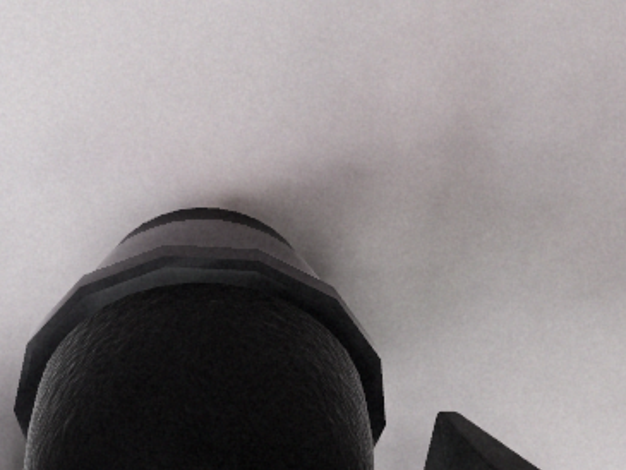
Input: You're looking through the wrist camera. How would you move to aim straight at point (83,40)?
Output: Left: 17 mm, up: 53 mm.
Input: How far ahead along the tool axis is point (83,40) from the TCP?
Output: 25 mm.
